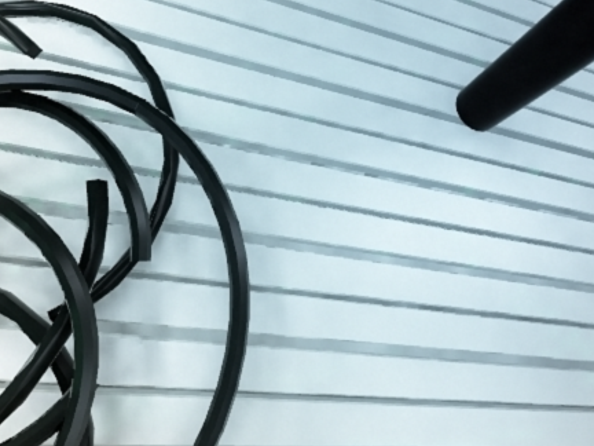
**Question:** What's the distance from my viewpoint to the black cables at (x=183, y=145)? (Unit: cm) Round it. Write numbers in words.
**Answer:** Twelve centimetres.

**Question:** Camera distance of point (x=552, y=252)? (Unit: cm) Round it. Write numbers in words.
**Answer:** Nineteen centimetres.

**Question:** Point (x=393, y=377) is how far from the camera? (Unit: cm) Round it. Write numbers in words.
**Answer:** Sixteen centimetres.

**Question:** Of the two, point (x=327, y=275) and point (x=40, y=419), which one is farther back?
**Answer:** Point (x=327, y=275).

**Question:** Please tell me the depth of point (x=127, y=205) as seen from the camera. (Unit: cm) Round it. Write numbers in words.
**Answer:** Twelve centimetres.

**Question:** Give an estimate of the distance between the black cables at (x=183, y=145) and point (x=48, y=274). (Unit: cm) Round it. Write numbers in words.
**Answer:** Seven centimetres.

